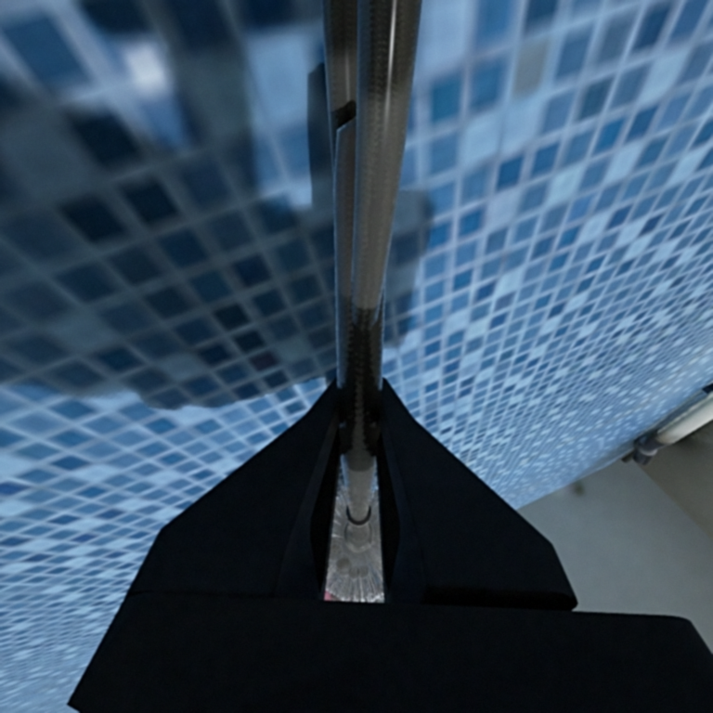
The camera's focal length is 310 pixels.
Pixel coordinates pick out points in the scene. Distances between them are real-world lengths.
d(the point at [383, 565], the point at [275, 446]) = 51 mm
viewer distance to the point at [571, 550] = 832 mm
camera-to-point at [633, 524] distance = 843 mm
